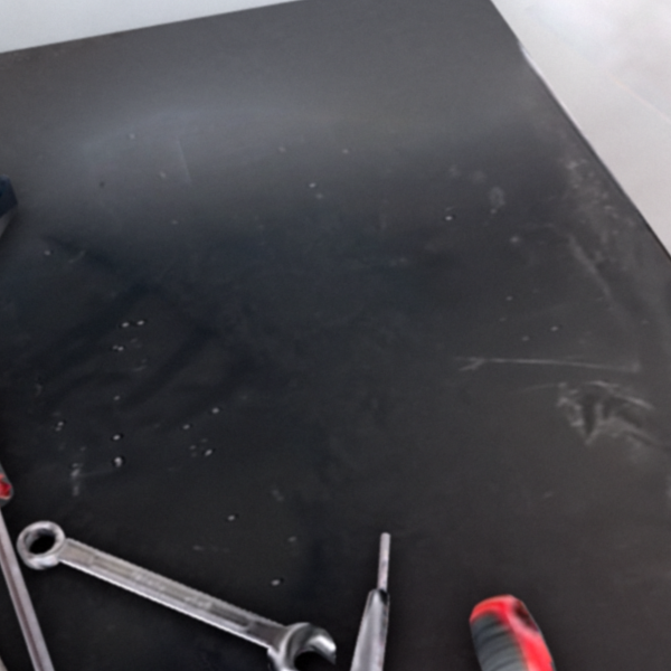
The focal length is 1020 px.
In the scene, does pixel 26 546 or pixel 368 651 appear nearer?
pixel 368 651

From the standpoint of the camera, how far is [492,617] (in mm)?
384

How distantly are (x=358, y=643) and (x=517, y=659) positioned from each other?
0.06m

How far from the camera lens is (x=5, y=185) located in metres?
0.55

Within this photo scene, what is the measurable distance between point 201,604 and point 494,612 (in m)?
0.12

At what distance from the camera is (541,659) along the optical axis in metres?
0.37

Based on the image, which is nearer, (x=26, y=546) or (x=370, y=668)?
(x=370, y=668)

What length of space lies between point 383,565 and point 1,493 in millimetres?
167

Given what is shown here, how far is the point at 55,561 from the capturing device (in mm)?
425

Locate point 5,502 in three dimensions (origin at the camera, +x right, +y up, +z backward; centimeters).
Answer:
(-14.5, -7.3, -44.1)

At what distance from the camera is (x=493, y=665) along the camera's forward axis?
0.38m

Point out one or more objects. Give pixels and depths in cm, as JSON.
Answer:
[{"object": "small silver wrench", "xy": [144, 585], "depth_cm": 41.3}]

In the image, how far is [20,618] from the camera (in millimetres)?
397

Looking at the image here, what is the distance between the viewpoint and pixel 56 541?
42.6 centimetres

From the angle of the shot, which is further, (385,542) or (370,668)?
(385,542)

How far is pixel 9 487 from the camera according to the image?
1.426 feet

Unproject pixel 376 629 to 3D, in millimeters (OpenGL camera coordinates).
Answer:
(16, -115, -395)
